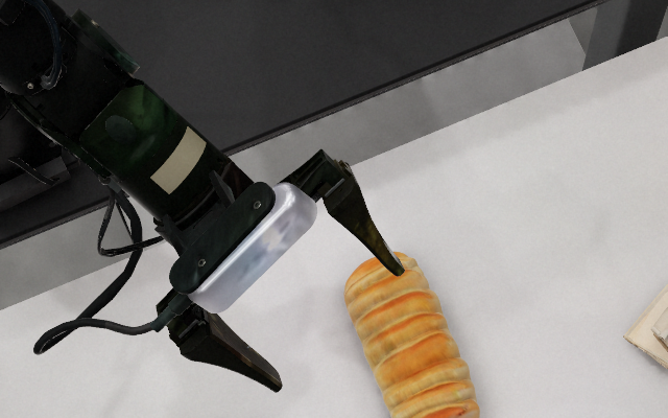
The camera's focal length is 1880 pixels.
The actual distance between pixel x=277, y=48 and pixel x=553, y=0 is close to 0.2 meters.
In camera coordinates, pixel x=518, y=84 has a depth of 2.0 meters.
Between pixel x=563, y=57 and pixel x=277, y=48, the nearer to the camera turns out to be pixel x=277, y=48.
Relative to the camera, pixel x=354, y=275 sits at a depth of 1.4 meters.
